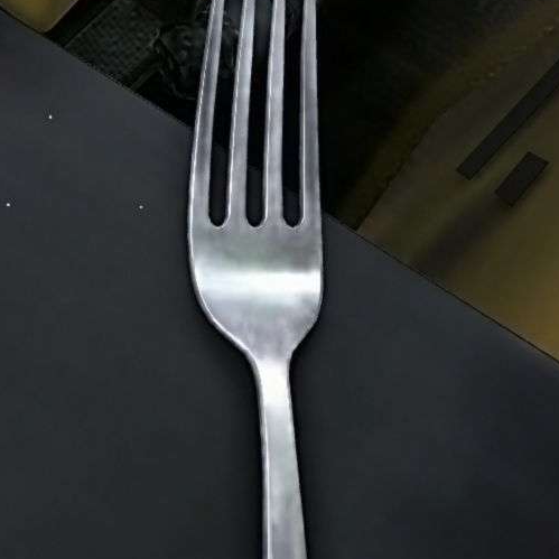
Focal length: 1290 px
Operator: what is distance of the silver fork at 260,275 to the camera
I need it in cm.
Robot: Estimated at 23.4cm.
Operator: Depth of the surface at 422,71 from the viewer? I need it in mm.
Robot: That's 1115mm.
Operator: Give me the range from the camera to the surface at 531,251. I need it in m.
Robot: The camera is 0.585m from the surface at 531,251.
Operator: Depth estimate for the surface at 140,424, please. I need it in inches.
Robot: Approximately 8.8in.
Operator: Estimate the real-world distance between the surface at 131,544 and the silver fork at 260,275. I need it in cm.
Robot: Approximately 5.3cm.
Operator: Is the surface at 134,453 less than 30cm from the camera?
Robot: yep
